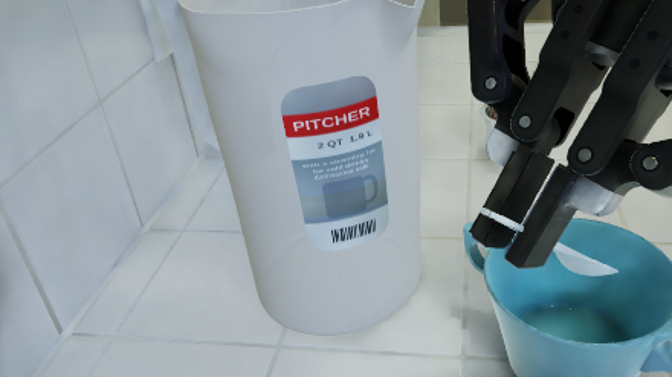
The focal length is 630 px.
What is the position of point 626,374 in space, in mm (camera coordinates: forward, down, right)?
(305, 91, 142)

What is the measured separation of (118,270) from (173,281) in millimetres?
48

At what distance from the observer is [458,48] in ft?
2.52

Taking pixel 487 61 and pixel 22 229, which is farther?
pixel 22 229

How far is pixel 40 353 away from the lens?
401 mm

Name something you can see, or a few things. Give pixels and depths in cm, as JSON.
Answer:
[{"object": "white translucent container", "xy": [292, 67], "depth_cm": 29.0}]

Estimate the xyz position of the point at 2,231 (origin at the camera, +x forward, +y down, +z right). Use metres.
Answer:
(0.367, 0.024, -0.188)

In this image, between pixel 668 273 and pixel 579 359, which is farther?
pixel 668 273

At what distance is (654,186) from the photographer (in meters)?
0.18

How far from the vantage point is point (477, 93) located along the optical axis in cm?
21.9

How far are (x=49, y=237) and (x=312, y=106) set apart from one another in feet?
0.69

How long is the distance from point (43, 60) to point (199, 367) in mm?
211

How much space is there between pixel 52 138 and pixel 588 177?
334 millimetres

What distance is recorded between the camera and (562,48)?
0.20 meters

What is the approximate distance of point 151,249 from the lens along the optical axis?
0.49 m

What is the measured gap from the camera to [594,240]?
35.7 centimetres

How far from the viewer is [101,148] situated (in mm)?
455

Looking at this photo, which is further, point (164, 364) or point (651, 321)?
point (164, 364)
